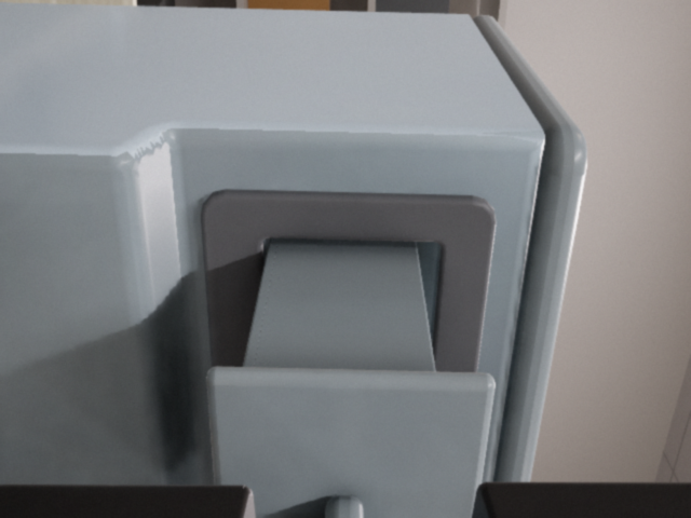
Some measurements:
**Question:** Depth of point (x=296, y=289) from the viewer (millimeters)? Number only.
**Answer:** 169

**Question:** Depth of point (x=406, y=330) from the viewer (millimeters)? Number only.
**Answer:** 155

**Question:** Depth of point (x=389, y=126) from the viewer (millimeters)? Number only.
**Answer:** 177

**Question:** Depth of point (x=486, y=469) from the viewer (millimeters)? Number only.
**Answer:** 221

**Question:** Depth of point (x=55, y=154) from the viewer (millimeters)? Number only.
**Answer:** 160

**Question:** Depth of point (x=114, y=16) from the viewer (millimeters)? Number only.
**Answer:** 274

